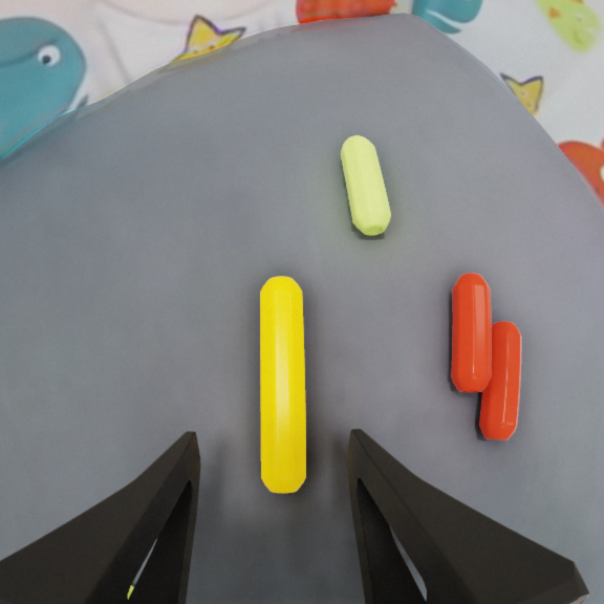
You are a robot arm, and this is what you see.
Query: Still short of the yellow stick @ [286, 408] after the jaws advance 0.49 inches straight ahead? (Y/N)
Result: Y
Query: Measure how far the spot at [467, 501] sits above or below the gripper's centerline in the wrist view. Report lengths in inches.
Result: 2.3 inches down
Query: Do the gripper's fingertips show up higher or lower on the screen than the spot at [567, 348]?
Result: lower
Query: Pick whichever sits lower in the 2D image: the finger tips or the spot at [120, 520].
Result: the spot at [120, 520]
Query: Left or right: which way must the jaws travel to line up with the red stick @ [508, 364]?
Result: right
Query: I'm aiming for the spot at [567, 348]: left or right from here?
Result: right
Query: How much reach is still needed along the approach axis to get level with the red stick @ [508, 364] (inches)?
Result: 1.5 inches
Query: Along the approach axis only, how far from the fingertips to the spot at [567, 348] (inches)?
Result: 2.2 inches
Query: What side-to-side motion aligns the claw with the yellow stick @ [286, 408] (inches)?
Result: 0.2 inches right
